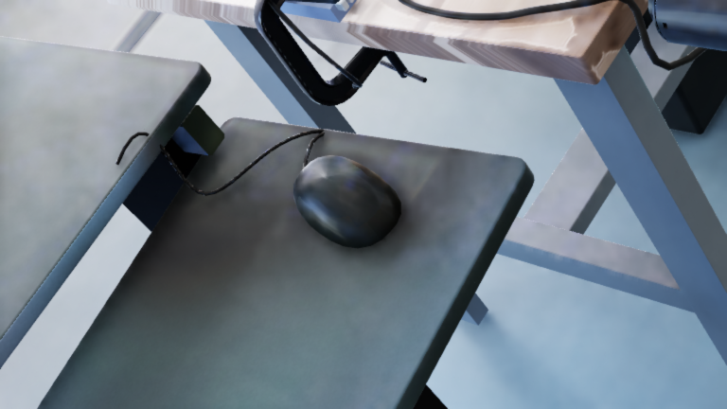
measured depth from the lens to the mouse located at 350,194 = 1.041 m
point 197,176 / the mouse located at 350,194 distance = 0.222 m
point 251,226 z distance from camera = 1.129 m
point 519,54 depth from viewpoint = 1.219 m
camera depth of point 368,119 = 2.612 m
